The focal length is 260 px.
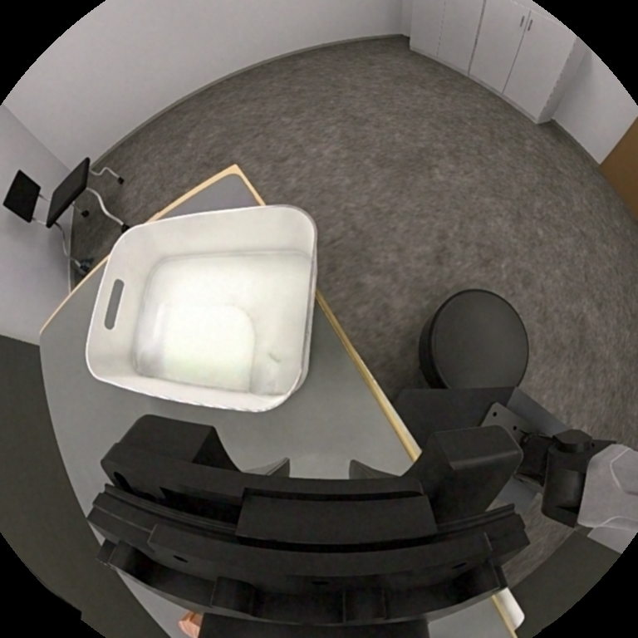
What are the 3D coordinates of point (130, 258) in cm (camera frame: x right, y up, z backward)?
(-28.1, 9.0, -31.9)

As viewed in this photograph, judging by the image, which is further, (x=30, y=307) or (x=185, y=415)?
(x=30, y=307)

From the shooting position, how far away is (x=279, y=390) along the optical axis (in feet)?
0.99

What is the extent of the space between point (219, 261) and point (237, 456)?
10.53 inches

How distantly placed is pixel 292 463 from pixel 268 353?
13.7cm

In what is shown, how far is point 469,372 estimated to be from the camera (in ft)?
2.61

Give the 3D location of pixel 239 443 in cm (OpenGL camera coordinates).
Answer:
(-9.8, -15.4, -29.3)

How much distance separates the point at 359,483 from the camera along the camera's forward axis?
36 mm

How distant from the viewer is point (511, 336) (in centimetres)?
80.7

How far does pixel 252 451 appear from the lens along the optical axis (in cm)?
28.9

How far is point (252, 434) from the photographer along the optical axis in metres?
0.29

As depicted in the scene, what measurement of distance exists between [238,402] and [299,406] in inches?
3.31

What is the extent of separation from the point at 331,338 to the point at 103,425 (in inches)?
16.06

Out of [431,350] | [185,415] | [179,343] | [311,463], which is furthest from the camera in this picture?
[431,350]

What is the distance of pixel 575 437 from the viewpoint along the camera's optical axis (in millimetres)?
152

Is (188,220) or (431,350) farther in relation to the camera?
(431,350)

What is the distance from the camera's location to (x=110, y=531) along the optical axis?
0.96 inches
